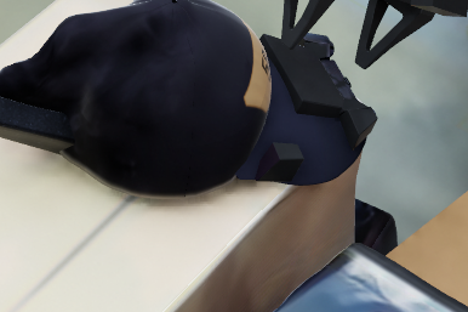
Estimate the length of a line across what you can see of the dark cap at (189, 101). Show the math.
Real size ≈ 28.1 cm
Endpoints: (42, 45), (353, 163)
Apparent size = √((353 - 42)² + (163 - 45)²) = 333 px
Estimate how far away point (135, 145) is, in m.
1.350
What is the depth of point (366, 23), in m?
1.506
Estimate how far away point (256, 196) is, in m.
1.423
